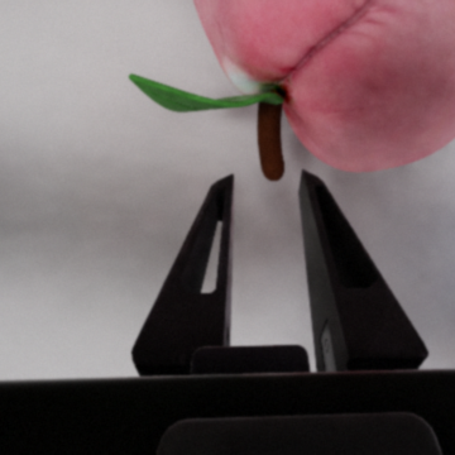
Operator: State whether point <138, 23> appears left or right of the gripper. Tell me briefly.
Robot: left
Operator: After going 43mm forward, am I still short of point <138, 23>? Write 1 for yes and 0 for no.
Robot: 1
